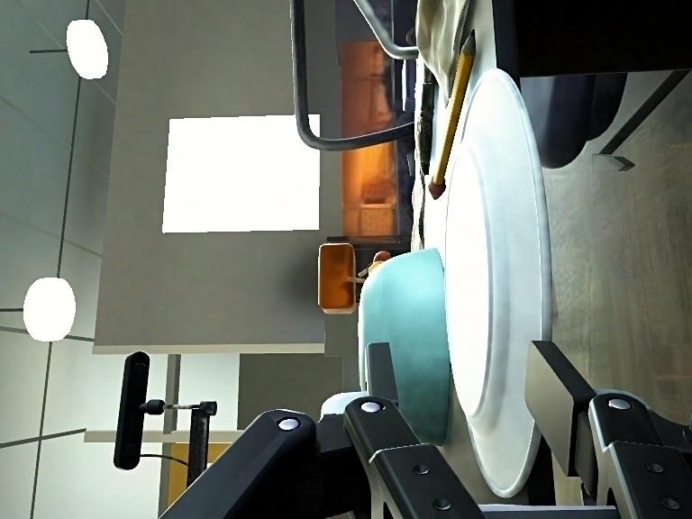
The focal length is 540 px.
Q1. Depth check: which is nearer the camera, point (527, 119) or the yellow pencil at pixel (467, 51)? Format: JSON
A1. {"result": "point (527, 119)"}

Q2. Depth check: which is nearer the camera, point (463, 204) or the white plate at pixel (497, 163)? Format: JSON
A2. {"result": "white plate at pixel (497, 163)"}

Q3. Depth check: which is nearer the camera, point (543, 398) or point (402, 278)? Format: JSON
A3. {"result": "point (543, 398)"}

